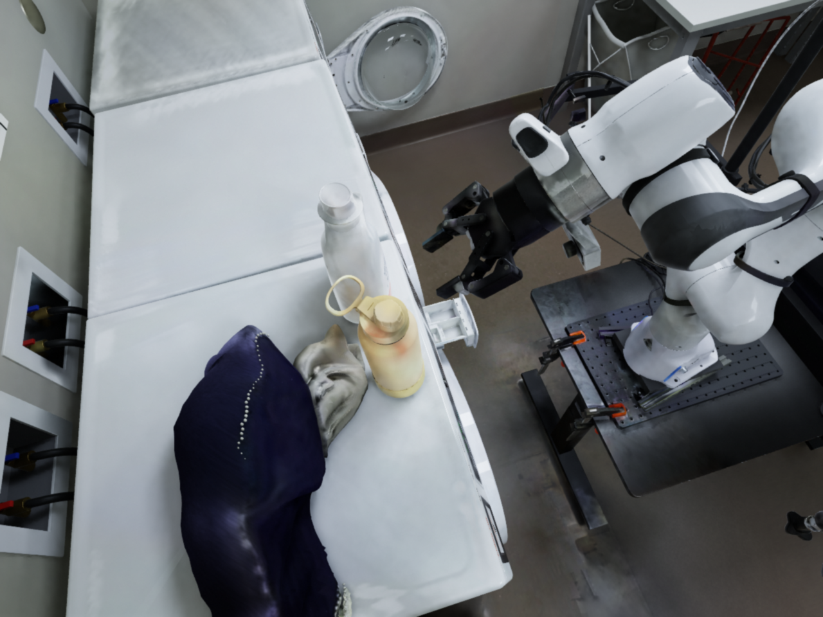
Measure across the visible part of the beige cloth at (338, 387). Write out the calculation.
Physical span ≈ 10.4 cm
Opposite edges: (311, 397), (366, 378)
Apparent span = √((366 − 311)² + (397 − 378)²) = 58 px
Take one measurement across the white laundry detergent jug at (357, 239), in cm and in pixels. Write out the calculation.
Physical span ≈ 9.7 cm
Opposite edges: (321, 249), (377, 235)
Apparent span = √((377 − 321)² + (249 − 235)²) = 58 px
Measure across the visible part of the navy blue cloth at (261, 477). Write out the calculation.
Physical span ≈ 21.4 cm
Opposite edges: (180, 493), (325, 466)
Apparent span = √((325 − 180)² + (493 − 466)²) = 147 px
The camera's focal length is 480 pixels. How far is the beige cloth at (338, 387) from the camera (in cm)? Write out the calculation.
Depth = focal length × physical span / apparent span = 480 × 10.4 / 58 = 86.1 cm
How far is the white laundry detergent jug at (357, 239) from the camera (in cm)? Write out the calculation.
Depth = focal length × physical span / apparent span = 480 × 9.7 / 58 = 80.3 cm
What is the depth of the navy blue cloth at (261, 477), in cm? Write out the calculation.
Depth = focal length × physical span / apparent span = 480 × 21.4 / 147 = 69.9 cm
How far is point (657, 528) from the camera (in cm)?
175.1
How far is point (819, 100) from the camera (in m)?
0.545
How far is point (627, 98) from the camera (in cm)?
46.0
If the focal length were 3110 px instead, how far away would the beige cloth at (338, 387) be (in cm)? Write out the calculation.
Depth = focal length × physical span / apparent span = 3110 × 10.4 / 58 = 557.7 cm
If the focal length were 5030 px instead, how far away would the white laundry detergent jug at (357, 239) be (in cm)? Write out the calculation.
Depth = focal length × physical span / apparent span = 5030 × 9.7 / 58 = 841.2 cm
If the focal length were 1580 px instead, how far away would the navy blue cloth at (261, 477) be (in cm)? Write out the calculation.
Depth = focal length × physical span / apparent span = 1580 × 21.4 / 147 = 230.0 cm
